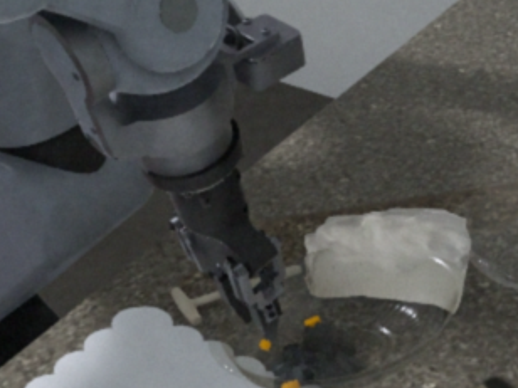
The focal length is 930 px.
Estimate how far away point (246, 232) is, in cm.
63.4
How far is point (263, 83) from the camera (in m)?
0.584
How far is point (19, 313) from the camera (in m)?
1.274
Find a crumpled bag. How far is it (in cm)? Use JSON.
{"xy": [412, 244], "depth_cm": 87.4}
